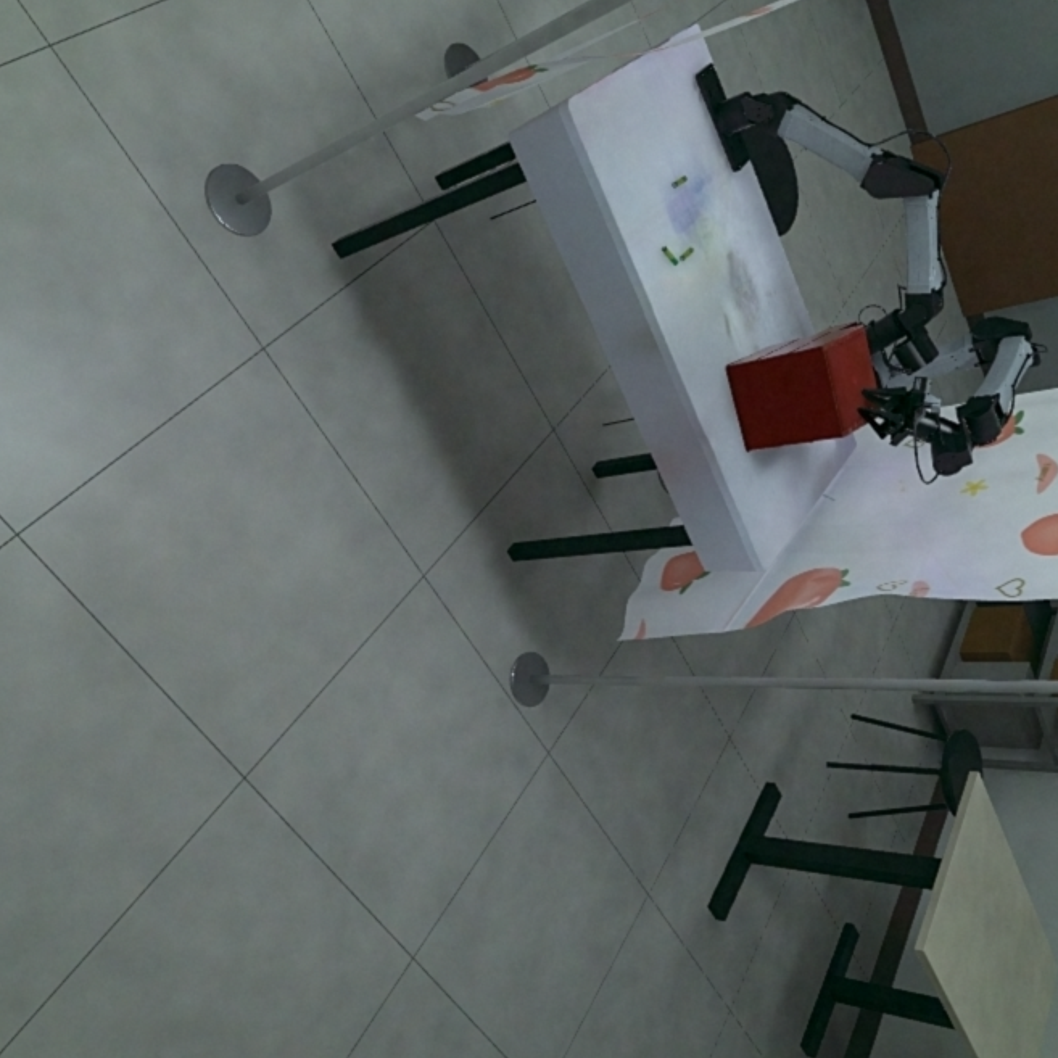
Teleop here, how wide is the red drawer box seen at 817,408 so I can set the jaws?
0.28 m.
